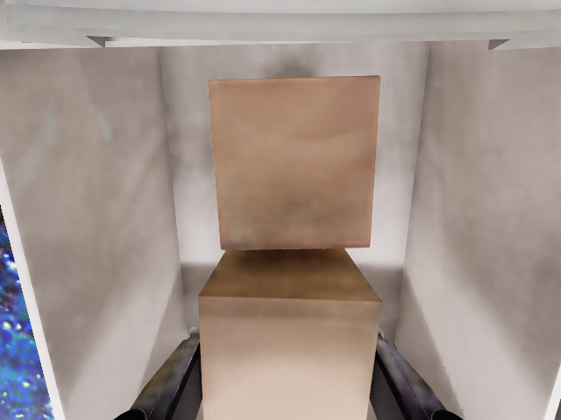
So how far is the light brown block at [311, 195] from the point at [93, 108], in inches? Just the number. 3.3
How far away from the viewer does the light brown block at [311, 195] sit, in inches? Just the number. 3.3
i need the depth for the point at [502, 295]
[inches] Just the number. 3.3
